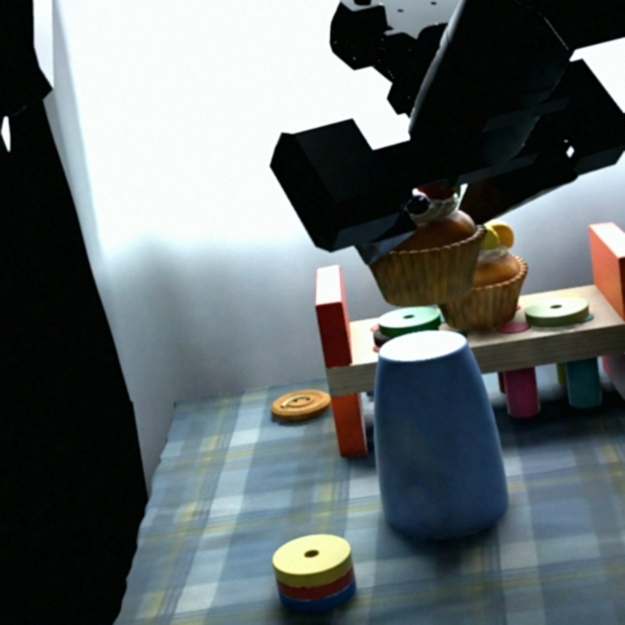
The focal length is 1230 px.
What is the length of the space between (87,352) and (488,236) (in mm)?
459

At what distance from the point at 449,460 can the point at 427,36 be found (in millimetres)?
245

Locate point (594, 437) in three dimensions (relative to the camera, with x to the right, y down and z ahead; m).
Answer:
(0.184, 0.082, 0.801)

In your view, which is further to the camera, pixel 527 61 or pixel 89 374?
pixel 89 374

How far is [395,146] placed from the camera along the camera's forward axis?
593 millimetres

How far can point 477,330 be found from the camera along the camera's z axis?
840mm

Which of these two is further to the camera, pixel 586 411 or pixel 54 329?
pixel 54 329

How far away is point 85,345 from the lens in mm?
1133

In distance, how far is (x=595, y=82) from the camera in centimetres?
64.0

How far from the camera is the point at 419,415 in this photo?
0.688 metres

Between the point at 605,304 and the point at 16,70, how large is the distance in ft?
1.634

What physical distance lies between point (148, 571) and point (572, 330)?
315 millimetres

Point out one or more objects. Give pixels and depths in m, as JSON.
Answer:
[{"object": "stacked rings", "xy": [315, 564], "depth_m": 0.651}]

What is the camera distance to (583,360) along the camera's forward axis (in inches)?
32.61

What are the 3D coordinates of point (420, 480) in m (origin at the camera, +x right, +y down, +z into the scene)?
(0.061, 0.096, 0.697)

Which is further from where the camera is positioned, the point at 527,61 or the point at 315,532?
the point at 315,532

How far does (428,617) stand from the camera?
0.629 m

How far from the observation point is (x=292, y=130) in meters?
0.583
